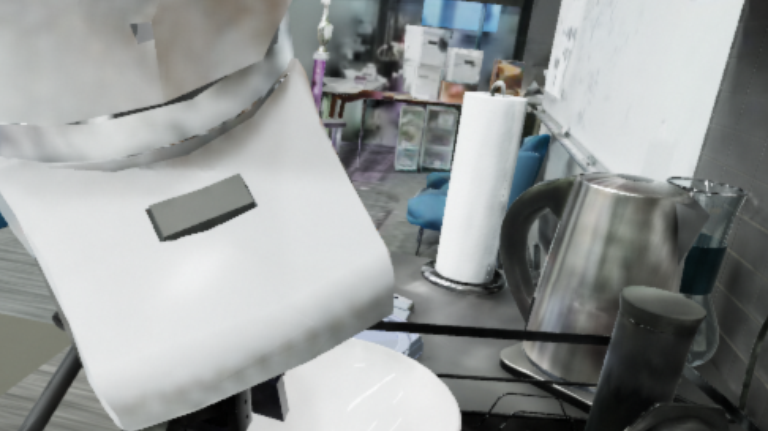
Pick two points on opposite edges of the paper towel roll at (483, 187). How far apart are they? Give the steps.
True size ≈ 8.9 cm
Endpoints: (450, 182), (510, 192)
Size in pixels = √((510 - 450)² + (192 - 182)²) = 61 px
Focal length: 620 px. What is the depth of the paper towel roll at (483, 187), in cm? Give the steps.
Depth = focal length × true size / size in pixels = 620 × 8.9 / 61 = 90.5 cm
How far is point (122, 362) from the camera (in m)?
0.11
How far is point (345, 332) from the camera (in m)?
0.13
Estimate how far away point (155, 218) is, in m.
0.12
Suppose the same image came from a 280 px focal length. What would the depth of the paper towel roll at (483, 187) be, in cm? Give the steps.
Depth = focal length × true size / size in pixels = 280 × 8.9 / 61 = 40.9 cm
